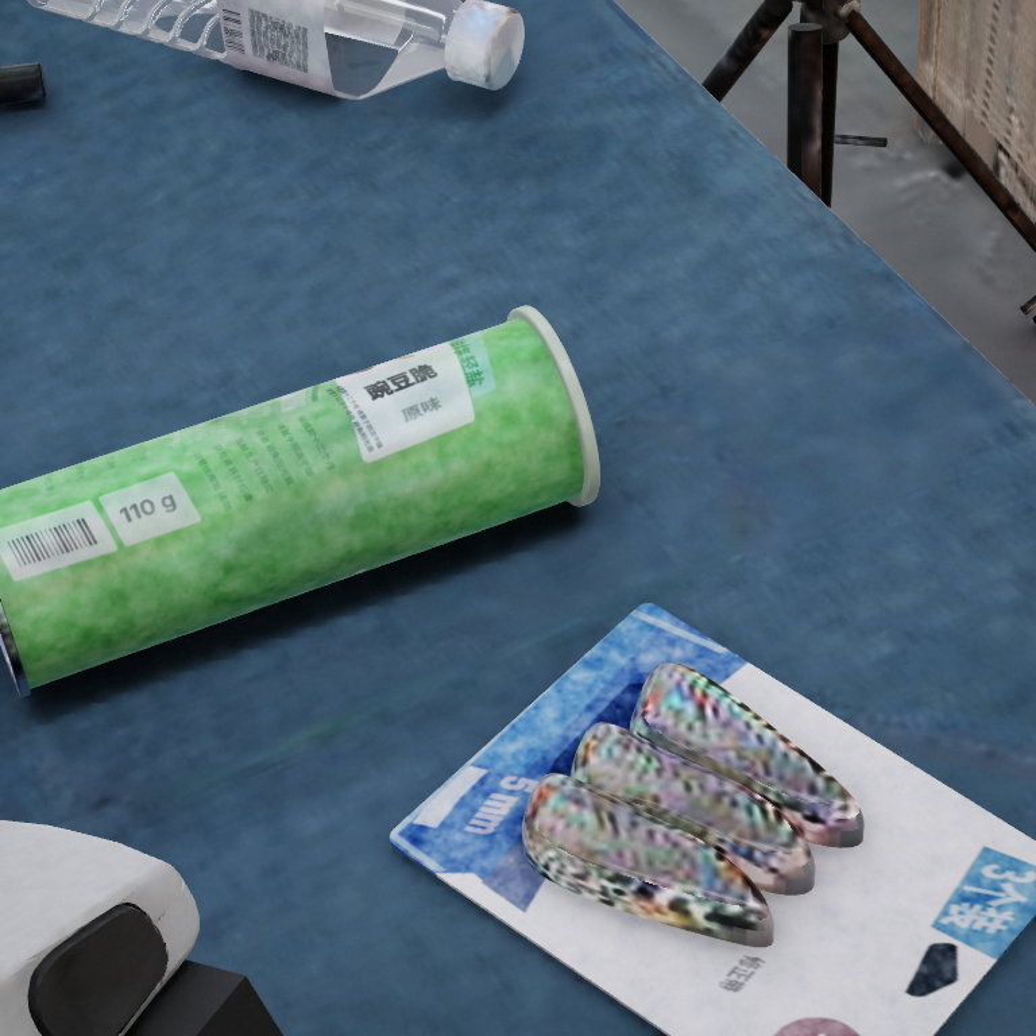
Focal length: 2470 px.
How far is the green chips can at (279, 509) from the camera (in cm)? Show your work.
True span ≈ 6.3 cm
Endpoints: (243, 408), (309, 590)
Span in the image = √((309 - 243)² + (590 - 408)²) = 194 px
Distance = focal length × true span / span in the image = 2470 × 6.3 / 194 = 80.2 cm
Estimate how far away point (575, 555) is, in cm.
83.7
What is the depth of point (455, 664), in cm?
80.9
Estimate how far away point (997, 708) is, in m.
0.783
